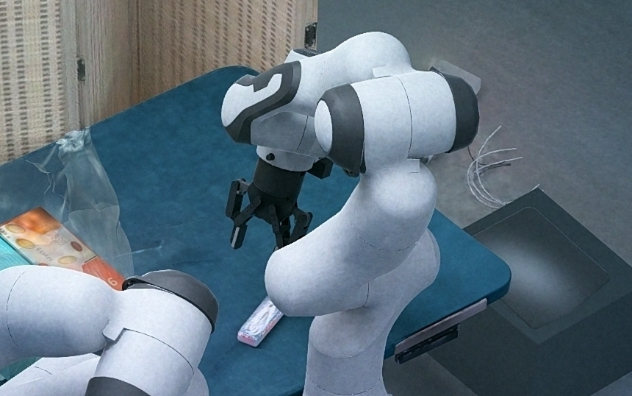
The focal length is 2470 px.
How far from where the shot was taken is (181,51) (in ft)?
15.296

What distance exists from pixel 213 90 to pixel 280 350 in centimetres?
68.6

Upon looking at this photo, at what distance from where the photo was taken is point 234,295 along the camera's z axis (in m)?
3.935

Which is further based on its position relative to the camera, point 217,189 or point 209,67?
point 209,67

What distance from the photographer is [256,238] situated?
404.9 centimetres

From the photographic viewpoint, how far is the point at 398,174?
321.2 centimetres

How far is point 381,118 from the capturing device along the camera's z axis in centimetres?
316.8

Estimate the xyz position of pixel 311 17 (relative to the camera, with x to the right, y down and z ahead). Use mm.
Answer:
(-8, -313, 4281)

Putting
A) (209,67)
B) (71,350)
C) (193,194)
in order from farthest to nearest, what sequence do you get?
(209,67)
(193,194)
(71,350)

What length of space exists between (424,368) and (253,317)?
1128mm

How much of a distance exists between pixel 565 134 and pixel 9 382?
2596 millimetres

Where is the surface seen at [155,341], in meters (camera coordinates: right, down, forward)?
(-0.189, 0.168, 2.904)

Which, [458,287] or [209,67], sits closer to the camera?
[458,287]

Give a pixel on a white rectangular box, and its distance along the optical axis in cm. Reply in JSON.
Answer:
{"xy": [259, 328], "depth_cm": 384.5}

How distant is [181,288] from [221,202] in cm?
117.9

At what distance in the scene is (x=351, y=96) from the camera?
10.407 feet

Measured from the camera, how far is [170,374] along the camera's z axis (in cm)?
290.3

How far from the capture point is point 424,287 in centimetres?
349.3
